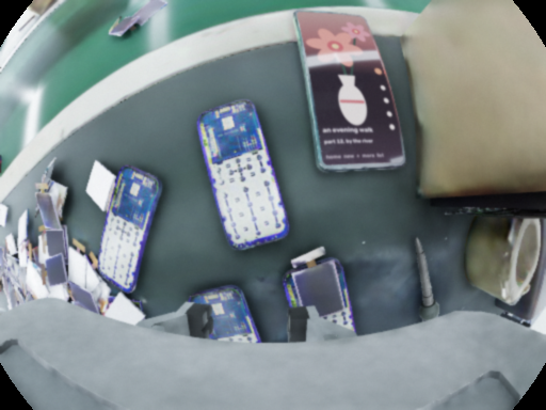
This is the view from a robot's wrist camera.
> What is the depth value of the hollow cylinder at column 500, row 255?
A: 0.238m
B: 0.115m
B
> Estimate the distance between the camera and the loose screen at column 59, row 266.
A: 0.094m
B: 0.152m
B
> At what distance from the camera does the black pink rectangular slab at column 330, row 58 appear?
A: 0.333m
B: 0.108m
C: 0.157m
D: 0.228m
C
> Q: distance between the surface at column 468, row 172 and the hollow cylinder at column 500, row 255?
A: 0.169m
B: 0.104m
B
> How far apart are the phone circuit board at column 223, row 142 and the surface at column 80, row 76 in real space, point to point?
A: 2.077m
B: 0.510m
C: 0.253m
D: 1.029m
C
